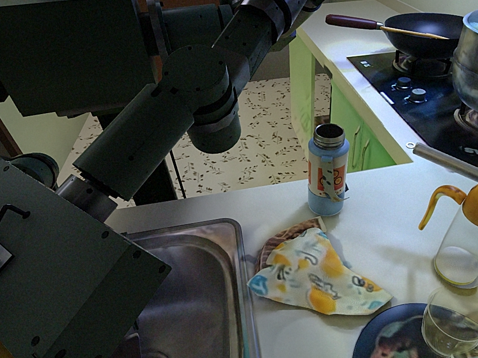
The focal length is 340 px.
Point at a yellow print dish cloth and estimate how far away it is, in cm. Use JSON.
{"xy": [305, 266], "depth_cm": 52.2}
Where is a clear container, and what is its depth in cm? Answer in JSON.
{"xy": [447, 306], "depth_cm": 45.7}
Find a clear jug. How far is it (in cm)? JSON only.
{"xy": [472, 260], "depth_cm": 47.7}
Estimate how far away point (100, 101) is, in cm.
72.2
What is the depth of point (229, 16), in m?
0.744
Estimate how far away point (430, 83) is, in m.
1.069
